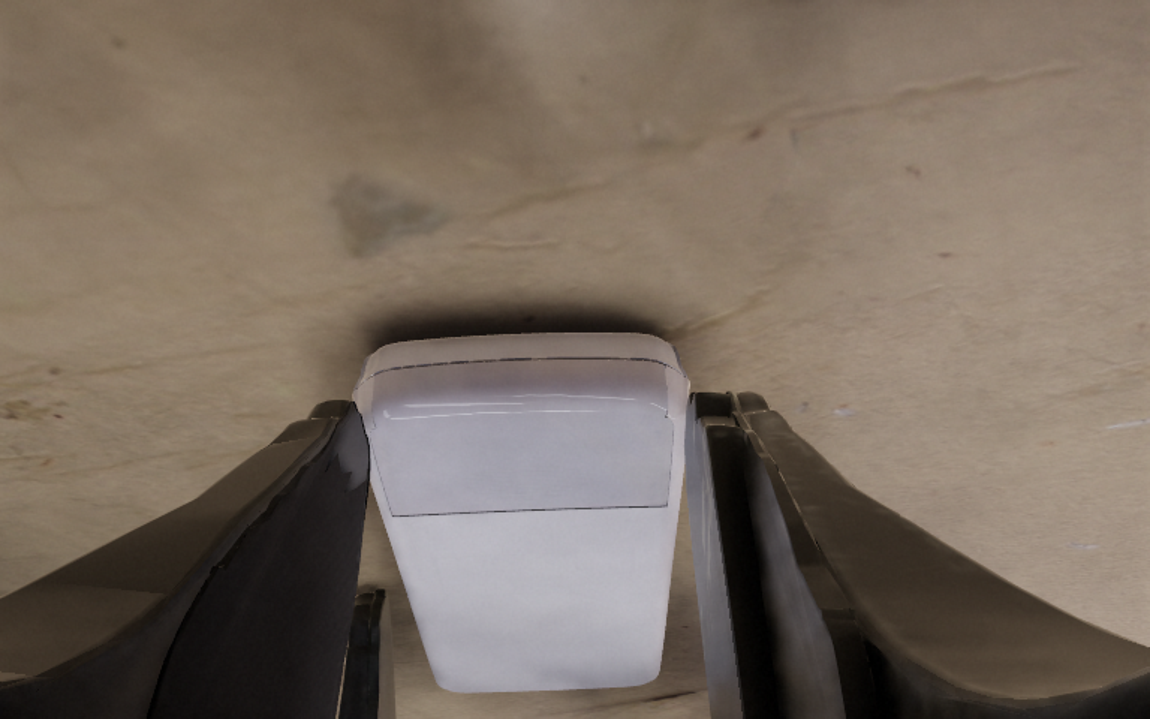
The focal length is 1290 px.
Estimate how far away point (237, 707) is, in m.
0.104
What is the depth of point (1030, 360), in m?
0.225
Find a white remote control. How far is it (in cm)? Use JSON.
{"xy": [511, 619], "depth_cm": 26.9}
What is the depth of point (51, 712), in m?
0.071
